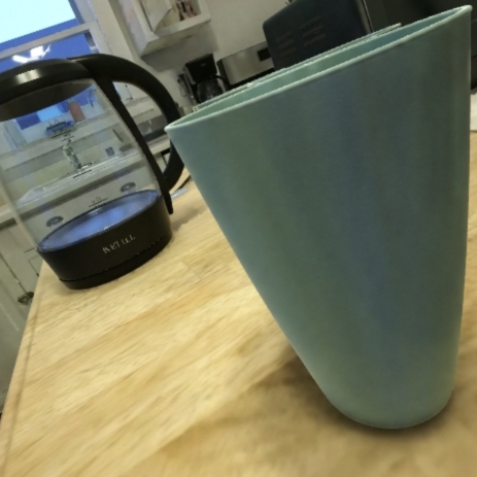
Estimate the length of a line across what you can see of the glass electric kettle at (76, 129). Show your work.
Physical size: about 20.1 cm
Edge pixels: (36, 61), (146, 248)
Apparent size = sqrt((146 - 36)^2 + (248 - 61)^2) = 217 px
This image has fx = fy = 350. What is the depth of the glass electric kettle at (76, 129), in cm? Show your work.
Distance = focal length * physical size / apparent size = 350 * 20.1 / 217 = 32.4 cm
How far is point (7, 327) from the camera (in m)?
1.595
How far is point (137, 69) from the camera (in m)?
0.378
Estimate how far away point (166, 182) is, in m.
0.417
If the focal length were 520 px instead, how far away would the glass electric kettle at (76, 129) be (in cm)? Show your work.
Distance = focal length * physical size / apparent size = 520 * 20.1 / 217 = 48.2 cm
